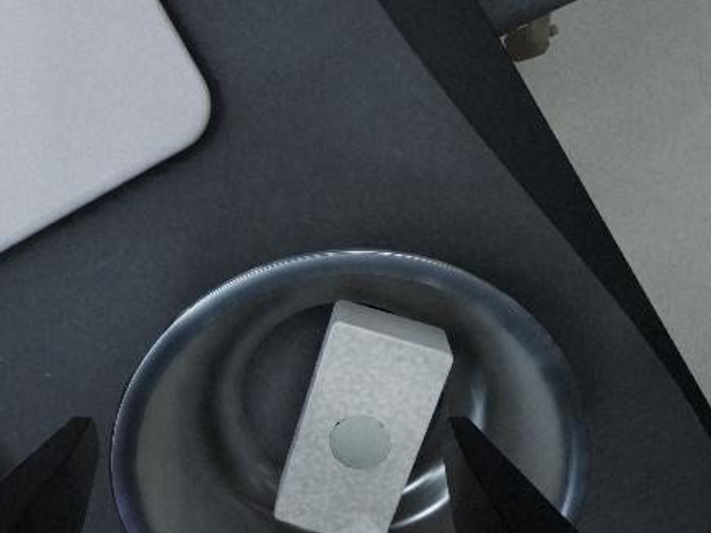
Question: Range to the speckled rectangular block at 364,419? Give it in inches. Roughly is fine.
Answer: 7 inches

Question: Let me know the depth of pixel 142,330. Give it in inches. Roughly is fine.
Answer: 8 inches

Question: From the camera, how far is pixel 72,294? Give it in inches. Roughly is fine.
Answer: 8 inches

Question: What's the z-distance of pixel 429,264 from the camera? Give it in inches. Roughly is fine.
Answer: 6 inches

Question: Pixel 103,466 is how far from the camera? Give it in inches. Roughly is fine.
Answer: 8 inches

